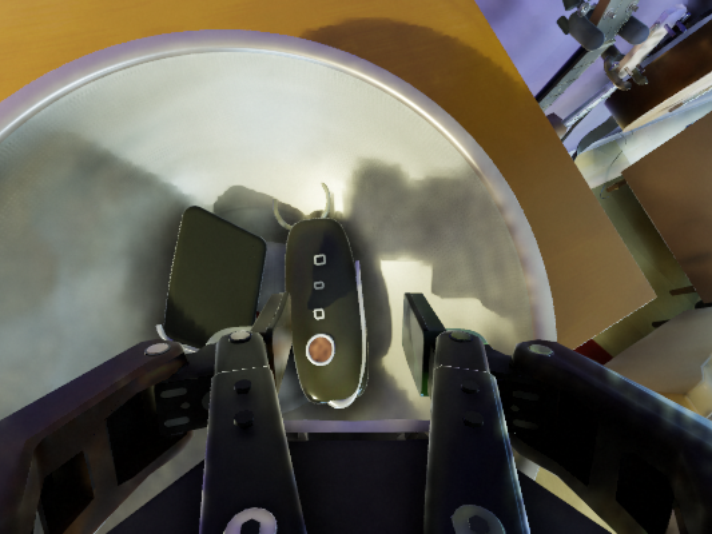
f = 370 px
Query: How far away from the viewer does the key fob seen at (315, 345) sit in cm? Reply in plain English.
Result: Somewhere near 15.6 cm.
Query: How far does the camera sit from the spot at pixel (241, 42) in cm? Reply in plain English.
Result: Estimated at 12.9 cm.
Query: For my depth test, please say which of the spot at pixel (259, 86) and the spot at pixel (75, 102) is the farther object. Reply in plain English.
Result: The spot at pixel (259, 86) is further.
Query: Straight-line distance, the spot at pixel (75, 102) to the key fob seen at (315, 345) in cm? Reply in plain English.
Result: That's roughly 12.2 cm.
Query: Give me the depth of the spot at pixel (0, 55). I need it in cm. Reply in plain English.
Result: About 18.2 cm from the camera.
Query: Does the spot at pixel (291, 84) or the spot at pixel (317, 235) sit farther from the camera? Reply in plain English.
Result: The spot at pixel (317, 235) is further.
